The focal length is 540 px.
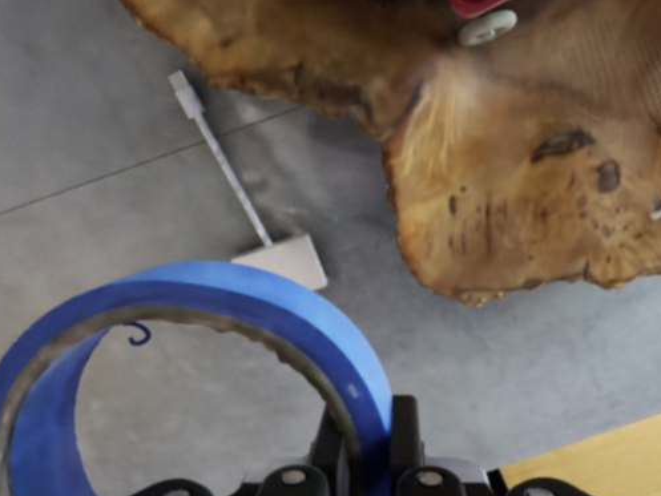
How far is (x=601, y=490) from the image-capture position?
1233 mm

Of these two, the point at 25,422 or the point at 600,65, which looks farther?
the point at 600,65

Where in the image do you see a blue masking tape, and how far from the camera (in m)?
(47,365), 0.125 m

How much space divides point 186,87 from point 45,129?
6.4 cm

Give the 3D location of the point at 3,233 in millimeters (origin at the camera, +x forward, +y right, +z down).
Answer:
(259, -144, -7)

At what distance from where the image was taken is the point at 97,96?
238 mm

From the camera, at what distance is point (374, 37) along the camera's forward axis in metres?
0.19

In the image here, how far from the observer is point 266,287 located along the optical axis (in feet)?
0.41

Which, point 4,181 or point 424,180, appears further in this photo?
point 4,181

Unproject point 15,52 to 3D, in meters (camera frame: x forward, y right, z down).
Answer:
(0.234, -0.126, -0.079)

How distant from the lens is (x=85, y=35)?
0.756 feet

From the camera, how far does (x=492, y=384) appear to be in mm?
280

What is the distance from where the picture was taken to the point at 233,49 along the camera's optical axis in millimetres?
189

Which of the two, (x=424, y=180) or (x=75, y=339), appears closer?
(x=75, y=339)

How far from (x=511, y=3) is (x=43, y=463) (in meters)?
0.22

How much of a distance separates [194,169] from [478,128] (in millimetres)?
125

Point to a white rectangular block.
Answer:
[297, 258]

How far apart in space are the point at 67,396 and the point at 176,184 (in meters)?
0.12

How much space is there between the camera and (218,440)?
0.29 meters
